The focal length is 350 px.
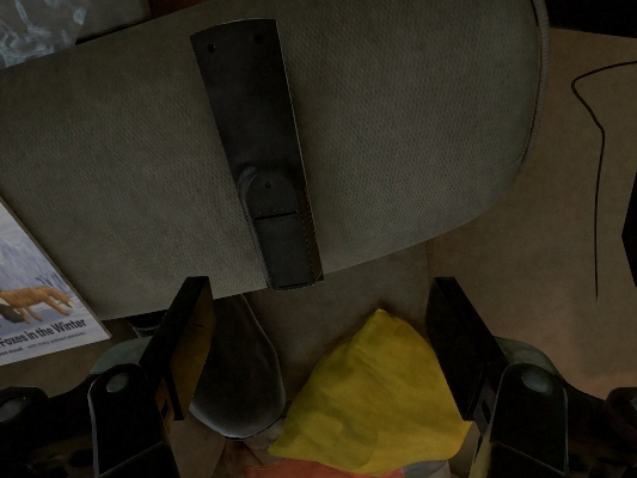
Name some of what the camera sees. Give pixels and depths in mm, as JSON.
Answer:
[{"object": "dark flat bar", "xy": [246, 65], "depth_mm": 200}, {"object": "yellow pillow", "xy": [414, 418], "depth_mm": 701}]

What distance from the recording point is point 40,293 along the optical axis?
0.292 m

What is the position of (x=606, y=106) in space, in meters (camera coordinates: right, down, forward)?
(0.787, -0.361, 0.987)

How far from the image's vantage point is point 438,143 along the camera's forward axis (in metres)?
0.251

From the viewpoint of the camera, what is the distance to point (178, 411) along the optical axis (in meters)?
0.088

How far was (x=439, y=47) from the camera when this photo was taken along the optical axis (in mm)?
227

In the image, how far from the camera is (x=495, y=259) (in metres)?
1.271

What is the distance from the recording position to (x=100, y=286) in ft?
0.993

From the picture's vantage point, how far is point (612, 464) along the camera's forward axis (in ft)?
0.240

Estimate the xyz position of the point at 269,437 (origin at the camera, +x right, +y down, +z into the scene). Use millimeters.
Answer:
(-140, 569, 1008)

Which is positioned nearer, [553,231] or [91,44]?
[91,44]

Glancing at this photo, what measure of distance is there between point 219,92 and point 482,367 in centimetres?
19.7

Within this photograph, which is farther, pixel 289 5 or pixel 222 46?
pixel 289 5

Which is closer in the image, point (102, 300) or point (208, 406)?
point (102, 300)

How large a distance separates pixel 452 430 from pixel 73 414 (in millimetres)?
809

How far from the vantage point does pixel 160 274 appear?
302 millimetres

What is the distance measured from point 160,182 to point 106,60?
3.53 inches

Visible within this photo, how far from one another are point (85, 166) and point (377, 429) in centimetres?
67.9
